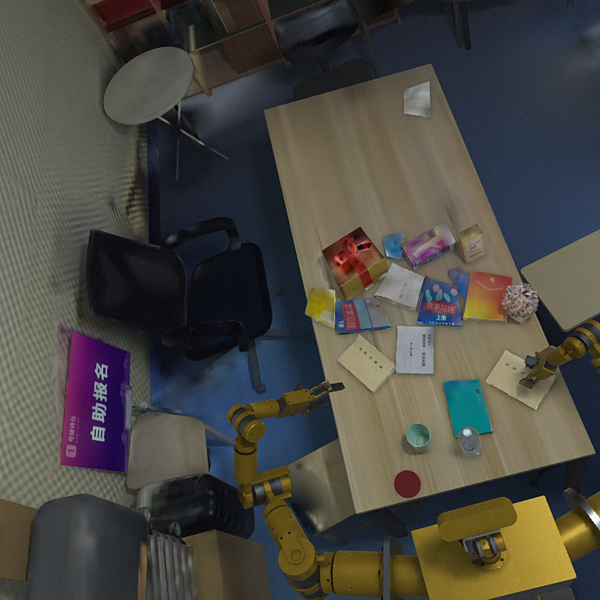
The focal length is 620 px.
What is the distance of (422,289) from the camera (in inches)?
96.58

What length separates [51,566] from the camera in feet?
5.966

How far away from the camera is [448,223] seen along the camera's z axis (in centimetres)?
256.6

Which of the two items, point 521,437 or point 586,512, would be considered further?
point 521,437

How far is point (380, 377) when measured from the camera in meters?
2.323

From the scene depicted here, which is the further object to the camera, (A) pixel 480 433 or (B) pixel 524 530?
(A) pixel 480 433

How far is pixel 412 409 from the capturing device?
7.391 feet

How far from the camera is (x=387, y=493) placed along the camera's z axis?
2145 millimetres

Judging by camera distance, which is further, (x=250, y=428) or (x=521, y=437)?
(x=521, y=437)

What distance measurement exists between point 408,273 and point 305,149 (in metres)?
0.915

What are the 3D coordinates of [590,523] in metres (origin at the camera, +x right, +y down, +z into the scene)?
(0.636, 0.489, 1.364)

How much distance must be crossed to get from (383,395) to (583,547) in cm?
102.1

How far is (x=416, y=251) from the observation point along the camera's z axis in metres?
2.484

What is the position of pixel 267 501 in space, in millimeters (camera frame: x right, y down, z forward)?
(-94, 582, 1801)

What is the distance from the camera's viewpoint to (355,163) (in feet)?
9.431

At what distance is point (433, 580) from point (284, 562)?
1.176 ft

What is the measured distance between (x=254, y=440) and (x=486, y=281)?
3.822ft
